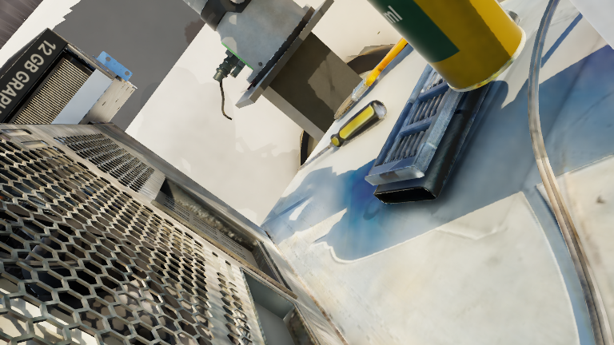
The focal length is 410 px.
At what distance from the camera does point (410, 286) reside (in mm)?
247

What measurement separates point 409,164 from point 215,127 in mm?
907

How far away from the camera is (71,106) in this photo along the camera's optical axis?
13.29 inches

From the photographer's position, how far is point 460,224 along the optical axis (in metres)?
0.241

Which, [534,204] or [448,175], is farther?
[448,175]

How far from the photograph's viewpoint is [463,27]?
23.3 cm

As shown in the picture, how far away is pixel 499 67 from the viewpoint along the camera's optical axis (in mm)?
246

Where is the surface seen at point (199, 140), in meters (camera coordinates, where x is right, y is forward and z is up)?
(-0.293, 1.105, 0.086)

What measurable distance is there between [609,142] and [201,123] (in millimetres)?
1016

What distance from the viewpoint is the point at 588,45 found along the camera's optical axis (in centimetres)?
23.3

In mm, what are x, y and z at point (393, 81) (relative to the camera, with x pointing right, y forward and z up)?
(106, 494, 112)

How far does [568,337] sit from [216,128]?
1036mm

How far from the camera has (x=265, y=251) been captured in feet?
1.223

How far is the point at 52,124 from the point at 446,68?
0.252m

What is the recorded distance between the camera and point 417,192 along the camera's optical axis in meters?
0.296

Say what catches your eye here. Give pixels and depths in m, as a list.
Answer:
- grey bit tray [405, 161]: 0.279 m
- paint brush [356, 93]: 0.551 m
- cord [596, 312]: 0.144 m

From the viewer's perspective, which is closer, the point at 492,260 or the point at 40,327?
the point at 40,327

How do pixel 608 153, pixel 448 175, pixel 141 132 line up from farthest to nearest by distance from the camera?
pixel 141 132 → pixel 448 175 → pixel 608 153
